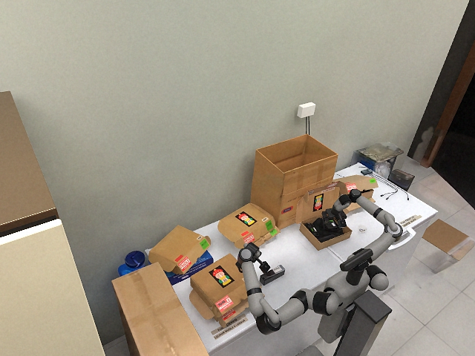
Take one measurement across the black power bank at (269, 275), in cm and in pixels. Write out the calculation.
Physical size ≈ 16.3 cm
Opposite edges: (259, 281), (284, 268)
Size in the image = √((284 − 259)² + (281 − 268)²) = 28 px
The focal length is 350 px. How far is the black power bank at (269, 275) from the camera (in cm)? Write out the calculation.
Distance = focal length × physical size ÷ size in the image = 350 × 16.3 ÷ 28 = 203.8 cm
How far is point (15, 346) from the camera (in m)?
0.91
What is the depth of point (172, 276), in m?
1.99
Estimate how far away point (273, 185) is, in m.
2.19
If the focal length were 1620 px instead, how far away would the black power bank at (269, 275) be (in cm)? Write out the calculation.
Distance = focal length × physical size ÷ size in the image = 1620 × 16.3 ÷ 28 = 943.1 cm
